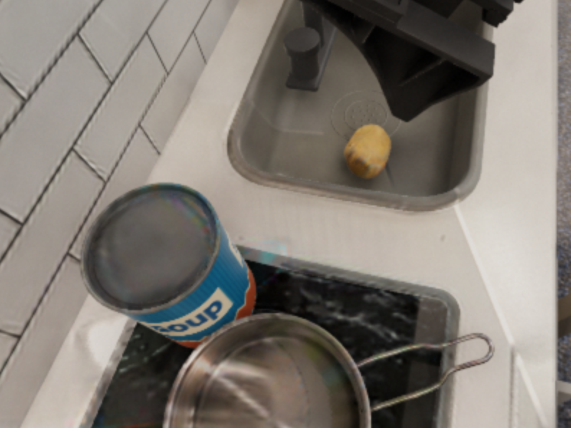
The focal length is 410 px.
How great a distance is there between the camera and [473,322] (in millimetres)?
236

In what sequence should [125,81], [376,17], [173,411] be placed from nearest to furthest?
[376,17] < [173,411] < [125,81]

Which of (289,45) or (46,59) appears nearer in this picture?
(46,59)

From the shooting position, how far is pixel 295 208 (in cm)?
28.8

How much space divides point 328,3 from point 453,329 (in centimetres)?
18.4

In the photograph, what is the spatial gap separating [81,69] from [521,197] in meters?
0.282

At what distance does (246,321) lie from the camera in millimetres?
220

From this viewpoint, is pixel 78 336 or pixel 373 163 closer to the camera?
pixel 78 336

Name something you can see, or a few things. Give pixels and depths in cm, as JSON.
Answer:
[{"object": "yellow potato", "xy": [373, 160], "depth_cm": 33.2}, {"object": "silver metal pot", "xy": [286, 394], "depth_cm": 22.7}, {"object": "soup can", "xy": [145, 276], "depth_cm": 18.5}]

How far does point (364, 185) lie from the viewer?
34.9 centimetres

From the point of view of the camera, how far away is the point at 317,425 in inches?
8.57

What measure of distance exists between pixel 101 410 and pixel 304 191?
180 mm

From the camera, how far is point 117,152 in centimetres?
28.0

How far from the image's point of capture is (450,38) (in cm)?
18.4

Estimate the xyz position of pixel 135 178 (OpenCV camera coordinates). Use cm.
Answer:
(-10.7, -2.5, 30.4)

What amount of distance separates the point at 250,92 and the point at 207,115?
0.040 m

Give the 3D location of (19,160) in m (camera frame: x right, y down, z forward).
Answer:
(-0.131, -0.027, 0.212)

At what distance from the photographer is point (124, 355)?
0.253m
